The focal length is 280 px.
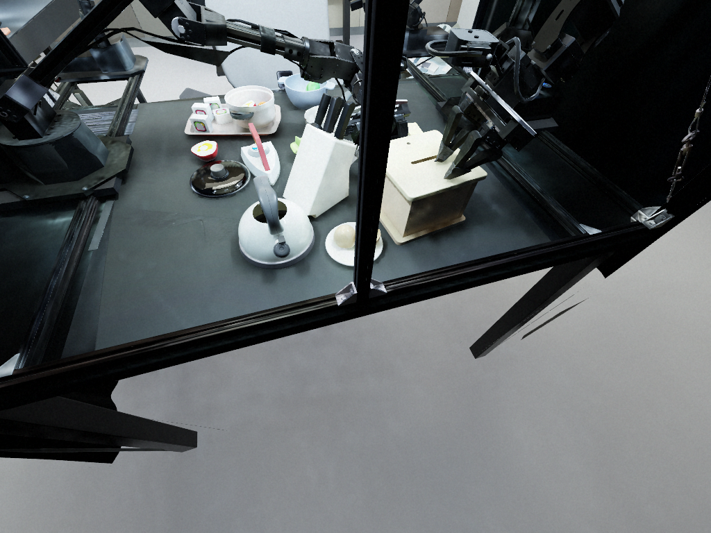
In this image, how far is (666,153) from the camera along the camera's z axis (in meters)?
0.52

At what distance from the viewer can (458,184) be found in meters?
0.44

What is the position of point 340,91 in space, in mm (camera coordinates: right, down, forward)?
(-45, -533, 858)

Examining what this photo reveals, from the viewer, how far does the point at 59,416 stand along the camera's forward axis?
1.616 feet

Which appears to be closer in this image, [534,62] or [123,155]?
[534,62]

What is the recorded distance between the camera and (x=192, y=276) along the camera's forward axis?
454 mm

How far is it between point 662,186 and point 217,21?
33.11 inches

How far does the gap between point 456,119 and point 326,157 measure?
207mm

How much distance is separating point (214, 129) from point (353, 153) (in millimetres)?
425

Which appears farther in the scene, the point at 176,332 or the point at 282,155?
the point at 282,155

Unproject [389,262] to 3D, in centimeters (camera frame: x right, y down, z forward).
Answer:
(5.8, -0.7, 48.4)

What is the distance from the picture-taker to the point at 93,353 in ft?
1.18

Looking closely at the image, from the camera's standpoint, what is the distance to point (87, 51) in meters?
0.81

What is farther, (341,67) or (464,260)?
(341,67)

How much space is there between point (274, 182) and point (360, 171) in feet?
1.28

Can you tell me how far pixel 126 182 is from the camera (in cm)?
58.1

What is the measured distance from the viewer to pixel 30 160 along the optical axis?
481mm
